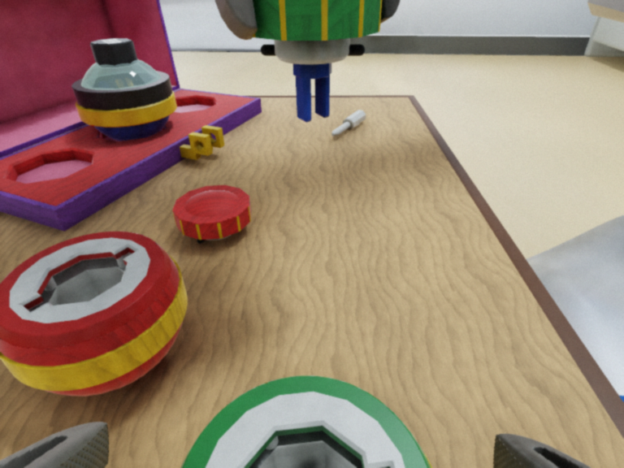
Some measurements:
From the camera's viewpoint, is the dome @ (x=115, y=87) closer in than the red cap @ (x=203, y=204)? No
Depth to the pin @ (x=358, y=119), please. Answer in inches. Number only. 15.4
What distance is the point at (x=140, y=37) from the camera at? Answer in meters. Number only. 0.443
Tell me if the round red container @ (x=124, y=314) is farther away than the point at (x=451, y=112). No
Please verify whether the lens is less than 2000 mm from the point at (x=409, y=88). Yes
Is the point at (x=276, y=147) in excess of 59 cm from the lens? No
